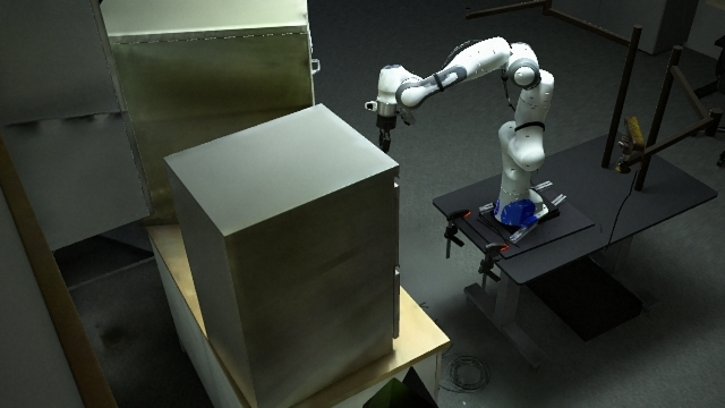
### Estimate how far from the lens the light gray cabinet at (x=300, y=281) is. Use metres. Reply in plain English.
The camera is separated from the light gray cabinet at (x=300, y=281) by 1.68 metres.

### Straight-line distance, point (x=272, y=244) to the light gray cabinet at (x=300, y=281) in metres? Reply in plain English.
Point (x=272, y=244) and the light gray cabinet at (x=300, y=281) sit about 0.17 metres from each other.

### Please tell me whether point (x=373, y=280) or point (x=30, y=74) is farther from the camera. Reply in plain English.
Depth comparison of point (x=373, y=280) and point (x=30, y=74): the farther is point (x=373, y=280).

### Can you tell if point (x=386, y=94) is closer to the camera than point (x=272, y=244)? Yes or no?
no

